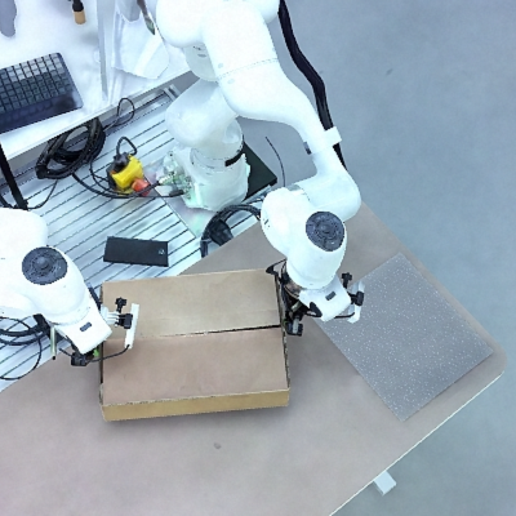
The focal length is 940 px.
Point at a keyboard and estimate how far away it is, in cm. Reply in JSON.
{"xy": [18, 85], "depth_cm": 229.6}
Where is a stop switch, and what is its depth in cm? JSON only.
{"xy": [133, 179], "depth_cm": 223.4}
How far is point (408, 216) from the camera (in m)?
3.199
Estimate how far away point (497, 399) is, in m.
2.885
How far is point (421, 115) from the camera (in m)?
3.419
